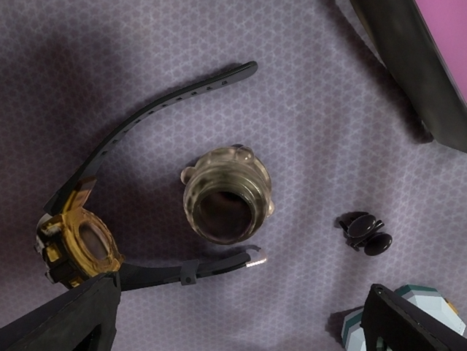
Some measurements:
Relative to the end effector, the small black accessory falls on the right.
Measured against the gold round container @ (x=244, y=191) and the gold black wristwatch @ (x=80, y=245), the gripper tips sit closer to the gold round container.
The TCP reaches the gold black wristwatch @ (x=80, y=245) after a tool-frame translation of 76 mm left, 21 mm down and 48 mm forward.
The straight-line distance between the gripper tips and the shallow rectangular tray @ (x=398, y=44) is 114 mm.
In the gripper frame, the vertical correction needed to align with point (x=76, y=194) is 1 mm up.
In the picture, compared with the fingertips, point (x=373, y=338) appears lower.
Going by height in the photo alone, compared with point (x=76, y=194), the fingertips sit lower.
